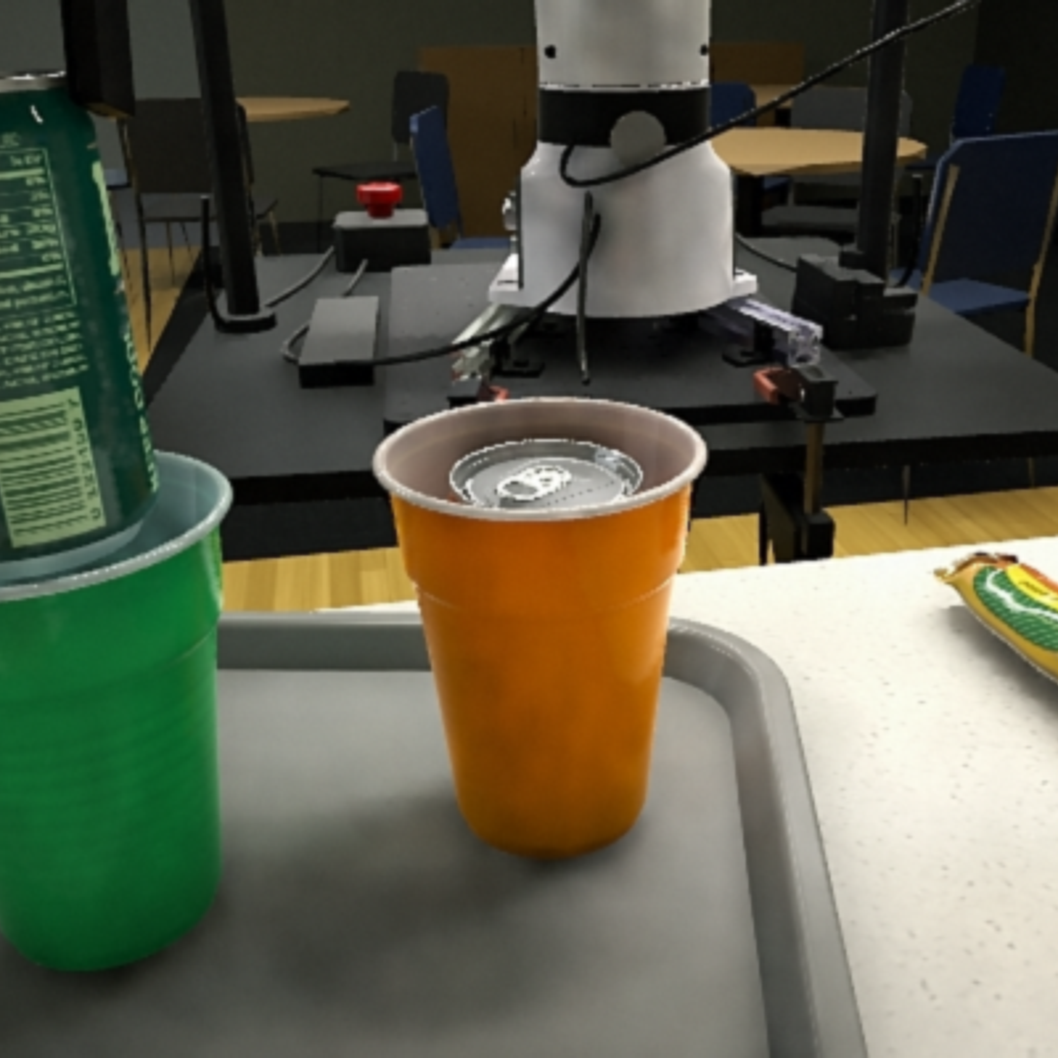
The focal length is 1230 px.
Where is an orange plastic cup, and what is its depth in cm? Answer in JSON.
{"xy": [559, 649], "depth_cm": 32.6}
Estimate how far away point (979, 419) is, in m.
0.755
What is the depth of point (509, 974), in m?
0.321
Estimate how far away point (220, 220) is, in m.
0.938
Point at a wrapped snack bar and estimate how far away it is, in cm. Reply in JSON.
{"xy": [1056, 644], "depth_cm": 44.2}
